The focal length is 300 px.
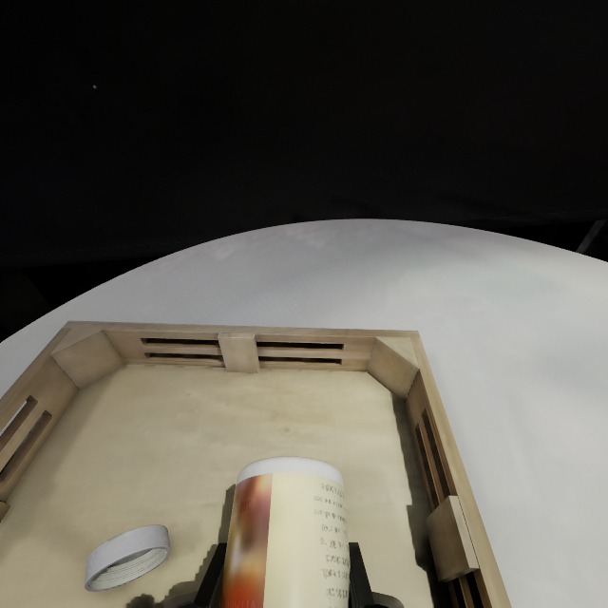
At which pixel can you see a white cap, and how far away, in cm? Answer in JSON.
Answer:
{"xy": [127, 551], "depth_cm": 15.2}

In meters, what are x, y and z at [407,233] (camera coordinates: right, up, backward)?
(0.164, 0.112, -0.479)

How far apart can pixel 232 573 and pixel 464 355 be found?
0.264 meters

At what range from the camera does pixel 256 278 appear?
0.389 metres

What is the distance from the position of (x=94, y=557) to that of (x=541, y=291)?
1.568 feet

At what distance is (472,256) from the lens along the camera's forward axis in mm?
430

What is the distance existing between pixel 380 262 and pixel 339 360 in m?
0.191

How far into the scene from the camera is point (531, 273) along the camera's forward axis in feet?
1.313

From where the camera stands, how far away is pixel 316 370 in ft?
0.917

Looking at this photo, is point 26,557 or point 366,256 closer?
point 26,557

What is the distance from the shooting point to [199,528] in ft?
0.624

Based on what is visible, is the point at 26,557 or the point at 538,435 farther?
the point at 538,435

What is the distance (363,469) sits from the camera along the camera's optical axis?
0.216m

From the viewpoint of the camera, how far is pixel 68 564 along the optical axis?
0.177m

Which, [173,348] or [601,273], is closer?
[173,348]

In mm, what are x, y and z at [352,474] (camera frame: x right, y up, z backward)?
(35, -121, -214)

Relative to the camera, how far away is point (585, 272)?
40.2 centimetres

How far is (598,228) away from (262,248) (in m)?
1.252
